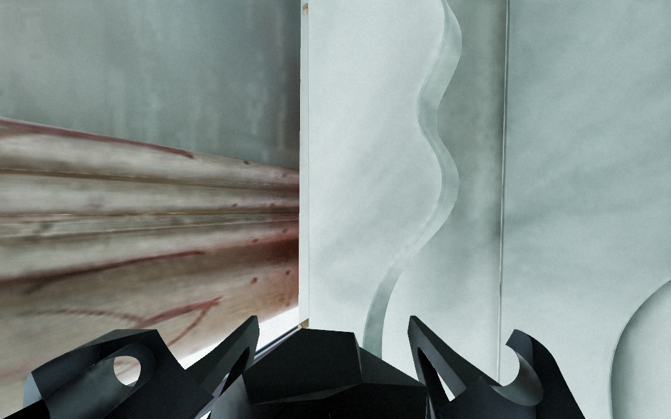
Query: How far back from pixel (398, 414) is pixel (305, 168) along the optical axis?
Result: 23.0 cm
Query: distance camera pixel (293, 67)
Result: 67.8 cm
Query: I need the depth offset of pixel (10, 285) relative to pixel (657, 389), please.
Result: 13.3 cm
